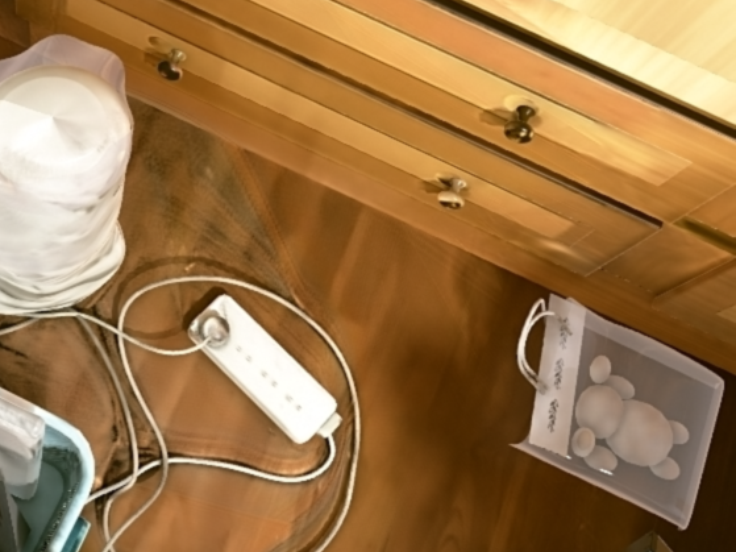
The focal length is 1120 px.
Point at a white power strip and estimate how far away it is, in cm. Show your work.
Position in the image: (269, 372)
Edge pixels: (204, 310), (328, 435)
Apparent size = sqrt((328 - 204)**2 + (435 - 310)**2) = 176 px
Actual size ~ 21.2 cm
Depth = focal length * actual size / apparent size = 1120 * 21.2 / 176 = 134.9 cm
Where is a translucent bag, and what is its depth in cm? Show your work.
Position in the image: (628, 401)
Edge pixels: (579, 477), (649, 337)
Apparent size = sqrt((649 - 579)**2 + (477 - 337)**2) = 157 px
Actual size ~ 20.1 cm
Depth = focal length * actual size / apparent size = 1120 * 20.1 / 157 = 143.4 cm
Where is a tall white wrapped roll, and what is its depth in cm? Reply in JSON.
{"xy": [44, 229], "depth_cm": 104.0}
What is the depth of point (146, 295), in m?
1.394
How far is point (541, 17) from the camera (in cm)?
96.8
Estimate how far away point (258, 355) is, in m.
1.359
